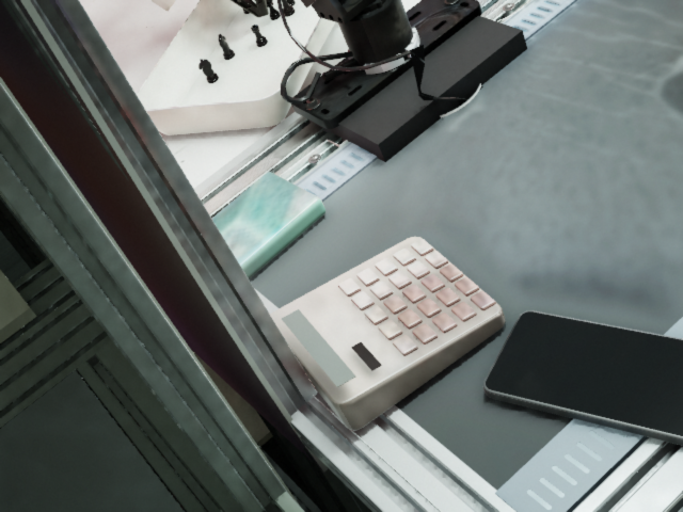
Please tell me the depth of the spot at (74, 94) as seen from the camera. Answer in millimeters. Digits only. 545
What is the distance between the camera and the phone at (560, 374)? Answer in millimeters. Digits only. 668
checking depth order, the spot at (236, 107) or the pink calculator at (370, 362) nearer the camera? pink calculator at (370, 362)
Of the two, the spot at (245, 35) and the spot at (364, 196), which is closest to the camera? spot at (364, 196)
In the actual world, the pink calculator at (370, 362) is how far from the phone at (560, 374)? Answer in millimeters. Digits only. 129
How far back from the spot at (0, 97) is the spot at (253, 302) along the optical axis? Answer in millimeters. Digits only. 202
how far away is the spot at (267, 57) from the camera in this shot
Answer in millimeters. Digits only. 1102
